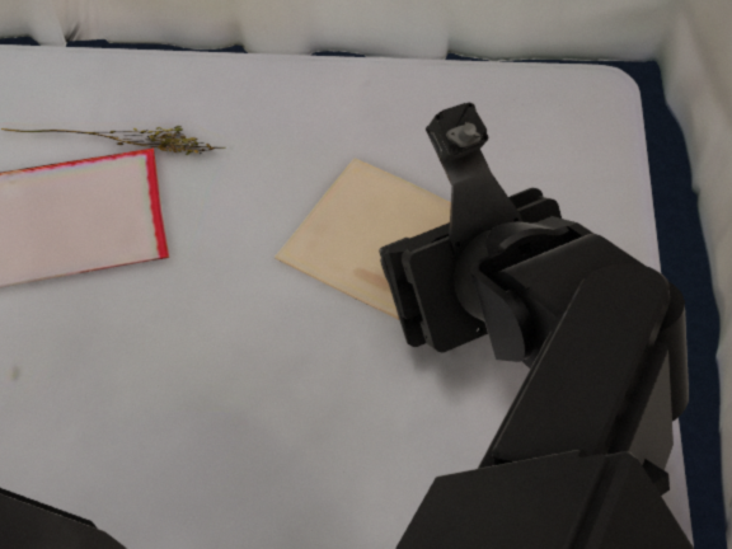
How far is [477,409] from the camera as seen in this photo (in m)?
0.73

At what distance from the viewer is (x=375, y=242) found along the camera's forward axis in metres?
0.80

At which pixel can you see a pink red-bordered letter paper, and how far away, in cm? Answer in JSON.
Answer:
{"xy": [46, 219], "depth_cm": 81.7}

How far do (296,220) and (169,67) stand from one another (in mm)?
191

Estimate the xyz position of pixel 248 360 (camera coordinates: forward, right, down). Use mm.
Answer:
(749, -76, 55)

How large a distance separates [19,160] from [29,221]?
66 mm

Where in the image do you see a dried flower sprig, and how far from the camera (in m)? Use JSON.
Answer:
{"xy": [178, 128], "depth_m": 0.860}

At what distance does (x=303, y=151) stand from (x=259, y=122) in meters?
0.05

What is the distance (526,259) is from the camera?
0.65 metres

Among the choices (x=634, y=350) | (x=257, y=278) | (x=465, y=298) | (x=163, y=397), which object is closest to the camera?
(x=634, y=350)

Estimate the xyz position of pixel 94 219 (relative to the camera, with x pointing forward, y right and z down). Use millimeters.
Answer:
(817, -192, -39)

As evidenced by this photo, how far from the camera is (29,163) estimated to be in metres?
0.85

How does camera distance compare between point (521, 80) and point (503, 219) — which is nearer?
point (503, 219)

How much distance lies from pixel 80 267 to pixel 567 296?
36.2cm

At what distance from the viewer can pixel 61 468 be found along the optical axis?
2.300ft

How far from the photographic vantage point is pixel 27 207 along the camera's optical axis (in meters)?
0.82

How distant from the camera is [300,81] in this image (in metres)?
0.91

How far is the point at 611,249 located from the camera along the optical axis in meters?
0.61

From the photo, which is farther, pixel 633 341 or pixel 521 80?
pixel 521 80
